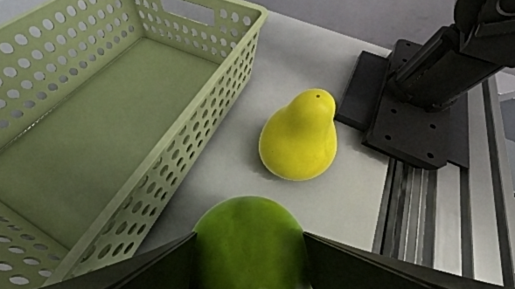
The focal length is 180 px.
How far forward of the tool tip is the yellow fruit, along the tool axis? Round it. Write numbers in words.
Six centimetres.

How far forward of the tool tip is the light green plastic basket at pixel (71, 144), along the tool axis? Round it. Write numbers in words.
Twelve centimetres.

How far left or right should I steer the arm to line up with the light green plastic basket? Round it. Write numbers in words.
Nineteen centimetres to the left.

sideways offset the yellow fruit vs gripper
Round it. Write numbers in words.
Five centimetres to the right.

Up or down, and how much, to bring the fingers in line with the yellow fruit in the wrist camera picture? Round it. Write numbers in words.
Four centimetres up.

